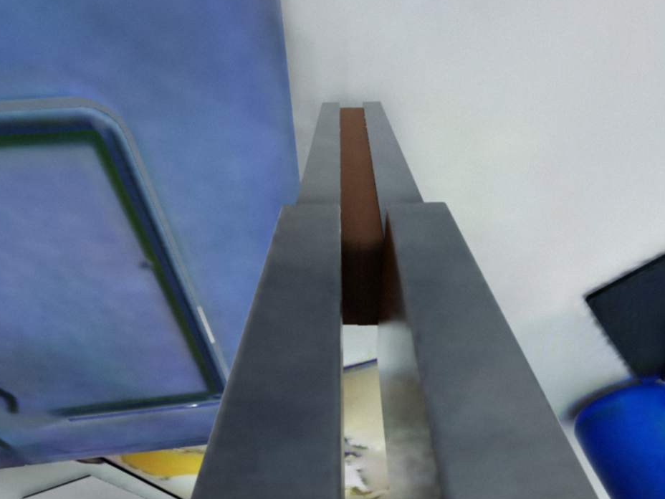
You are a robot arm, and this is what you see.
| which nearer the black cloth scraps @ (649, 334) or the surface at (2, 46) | the surface at (2, 46) |
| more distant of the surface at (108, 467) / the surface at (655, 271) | the surface at (108, 467) |
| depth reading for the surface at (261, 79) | 8.0 cm |
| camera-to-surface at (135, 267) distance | 11.0 cm |
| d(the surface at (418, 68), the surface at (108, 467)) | 24.0 cm |
